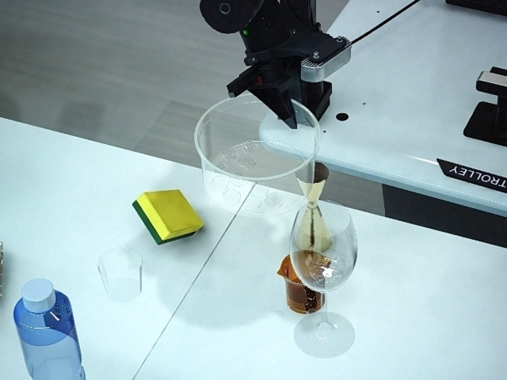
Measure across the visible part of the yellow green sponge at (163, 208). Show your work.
Actual size ≈ 7.7 cm
Opposite edges: (152, 191), (183, 238)
Apparent size = √((183 - 152)² + (238 - 191)²) = 56 px
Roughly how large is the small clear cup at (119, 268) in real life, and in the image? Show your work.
Actual size ≈ 7.3 cm
Opposite edges: (119, 247), (119, 303)
Apparent size = 303 - 247 = 56 px
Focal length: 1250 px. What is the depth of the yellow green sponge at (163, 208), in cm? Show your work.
Distance = focal length × actual size / apparent size = 1250 × 7.7 / 56 = 171.9 cm
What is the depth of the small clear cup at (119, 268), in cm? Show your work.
Distance = focal length × actual size / apparent size = 1250 × 7.3 / 56 = 162.9 cm
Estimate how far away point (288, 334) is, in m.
1.57
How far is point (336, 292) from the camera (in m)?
1.62
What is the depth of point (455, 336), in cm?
155.4
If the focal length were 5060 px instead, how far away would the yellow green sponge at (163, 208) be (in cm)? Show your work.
Distance = focal length × actual size / apparent size = 5060 × 7.7 / 56 = 695.8 cm
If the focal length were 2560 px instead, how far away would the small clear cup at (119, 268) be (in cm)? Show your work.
Distance = focal length × actual size / apparent size = 2560 × 7.3 / 56 = 333.7 cm
